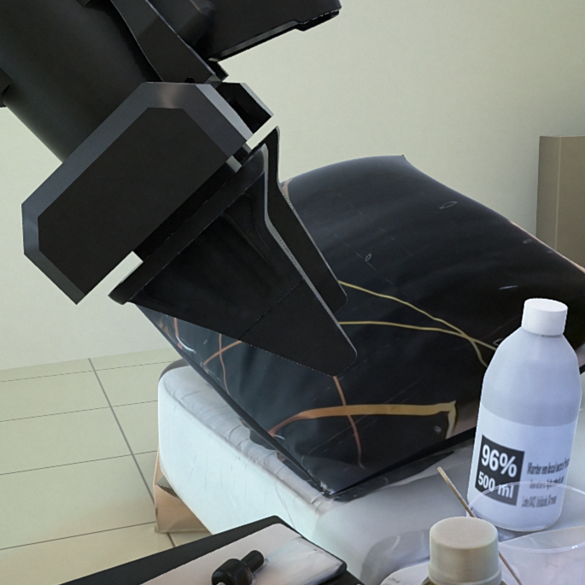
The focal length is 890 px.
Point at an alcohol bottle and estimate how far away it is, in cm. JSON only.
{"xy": [514, 440], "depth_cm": 64.0}
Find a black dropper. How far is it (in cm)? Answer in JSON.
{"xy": [231, 576], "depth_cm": 51.3}
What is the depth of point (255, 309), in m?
0.27
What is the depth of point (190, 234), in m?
0.24
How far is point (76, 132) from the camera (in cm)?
28.1
